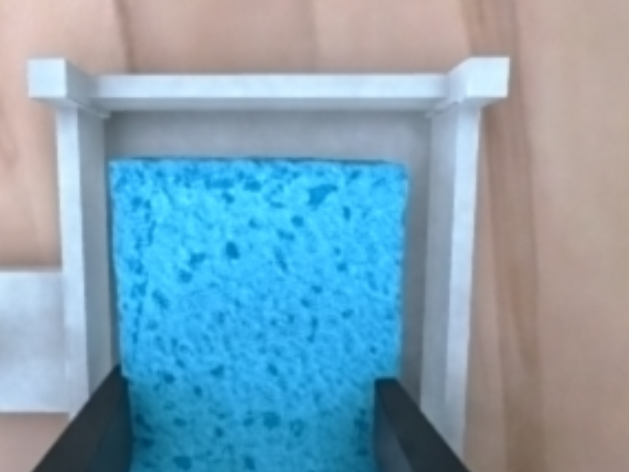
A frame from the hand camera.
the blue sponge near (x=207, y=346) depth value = 0.10 m
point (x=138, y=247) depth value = 0.10 m
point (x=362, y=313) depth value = 0.11 m
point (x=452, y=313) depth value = 0.12 m
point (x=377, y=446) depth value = 0.11 m
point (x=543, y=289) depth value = 0.15 m
